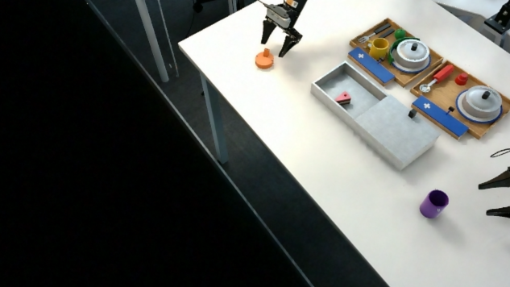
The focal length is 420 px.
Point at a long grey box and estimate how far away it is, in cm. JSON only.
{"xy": [402, 147], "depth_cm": 111.9}
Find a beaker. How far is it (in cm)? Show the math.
Location: (429, 205)
Opposite edges: (423, 215), (443, 192)
Size in the image = sqrt((443 - 423)^2 + (215 - 192)^2) = 30 px
True size ≈ 7.6 cm
Depth = focal length * true size / size in the image = 420 * 7.6 / 30 = 106.4 cm
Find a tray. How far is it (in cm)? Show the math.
Location: (436, 102)
Opposite edges: (421, 80), (493, 125)
Size in the image = sqrt((493 - 421)^2 + (125 - 80)^2) = 85 px
True size ≈ 23.9 cm
Depth = focal length * true size / size in the image = 420 * 23.9 / 85 = 118.1 cm
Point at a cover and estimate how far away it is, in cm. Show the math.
Location: (479, 100)
Opposite edges: (472, 115), (491, 87)
Size in the image = sqrt((491 - 472)^2 + (115 - 87)^2) = 34 px
True size ≈ 10.0 cm
Depth = focal length * true size / size in the image = 420 * 10.0 / 34 = 123.5 cm
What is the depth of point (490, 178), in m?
1.11
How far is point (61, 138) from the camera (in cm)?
222.7
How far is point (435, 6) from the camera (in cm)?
143.0
